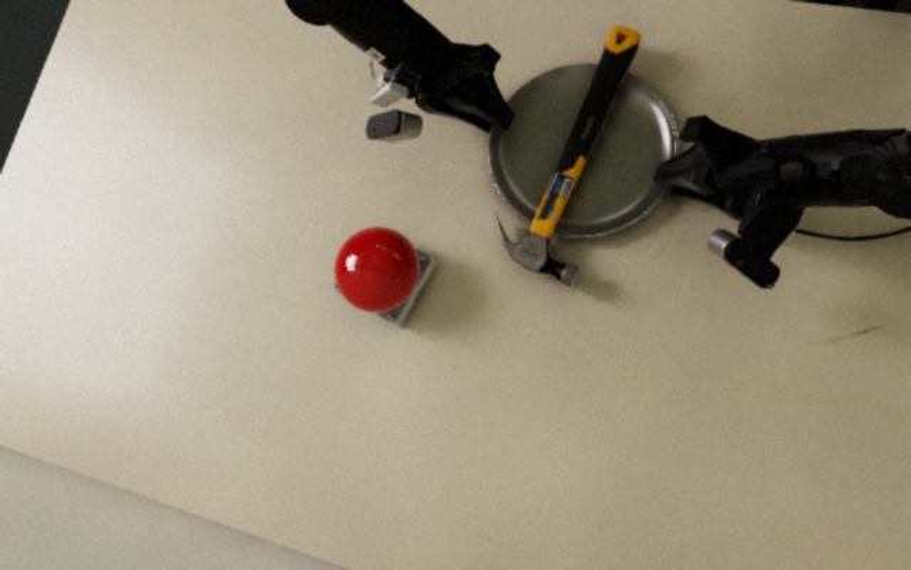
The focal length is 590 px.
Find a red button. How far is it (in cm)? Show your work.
Location: (382, 282)
Edges: (340, 248), (418, 293)
Size in pixels = √((418 − 340)² + (293 − 248)²) = 90 px
Actual size ≈ 9.5 cm
Distance = focal length × actual size ÷ size in pixels = 590 × 9.5 ÷ 90 = 62.3 cm
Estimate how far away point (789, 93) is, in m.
0.622
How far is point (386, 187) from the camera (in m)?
0.679
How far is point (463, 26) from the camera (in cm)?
70.4
